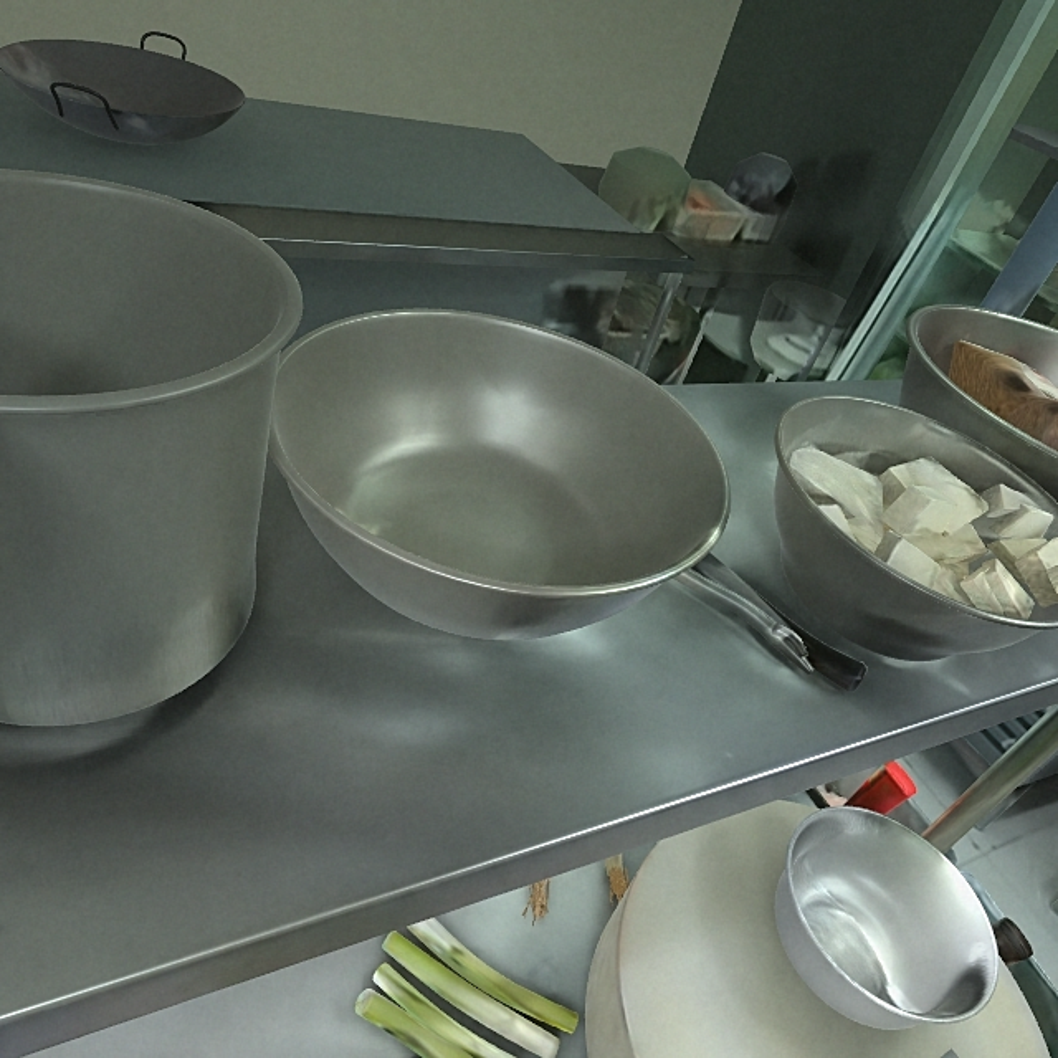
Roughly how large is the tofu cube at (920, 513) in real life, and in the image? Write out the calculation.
Real size ≈ 2.9 cm
Edge pixels: (899, 497), (943, 530)
Size in the image = √((943 − 899)² + (530 − 497)²) = 55 px
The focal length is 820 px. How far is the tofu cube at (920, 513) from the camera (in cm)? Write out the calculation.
Distance from the camera = focal length × real size ÷ size in the image = 820 × 2.9 ÷ 55 = 43.2 cm
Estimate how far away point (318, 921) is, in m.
0.266
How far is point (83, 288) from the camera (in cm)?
31.8
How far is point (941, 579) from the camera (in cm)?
40.2
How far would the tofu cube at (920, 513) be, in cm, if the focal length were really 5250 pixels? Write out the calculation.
Distance from the camera = focal length × real size ÷ size in the image = 5250 × 2.9 ÷ 55 = 276.8 cm
